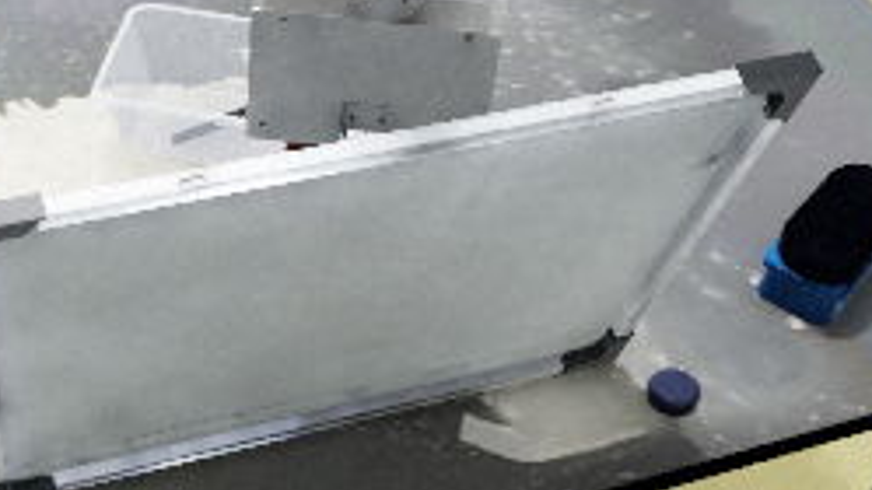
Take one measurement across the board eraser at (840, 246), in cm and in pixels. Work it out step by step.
Physical size: about 6.4 cm
Endpoints: (796, 210), (871, 272)
Size in pixels = sqrt((871 - 796)^2 + (272 - 210)^2) = 97 px
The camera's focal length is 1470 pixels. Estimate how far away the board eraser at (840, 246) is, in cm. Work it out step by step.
Distance from the camera = focal length * physical size / size in pixels = 1470 * 6.4 / 97 = 97.0 cm
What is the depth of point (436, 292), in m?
0.782
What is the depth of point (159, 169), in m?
1.039
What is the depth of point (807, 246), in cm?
95.1
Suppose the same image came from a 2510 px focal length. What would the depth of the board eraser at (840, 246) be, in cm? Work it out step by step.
Distance from the camera = focal length * physical size / size in pixels = 2510 * 6.4 / 97 = 165.6 cm
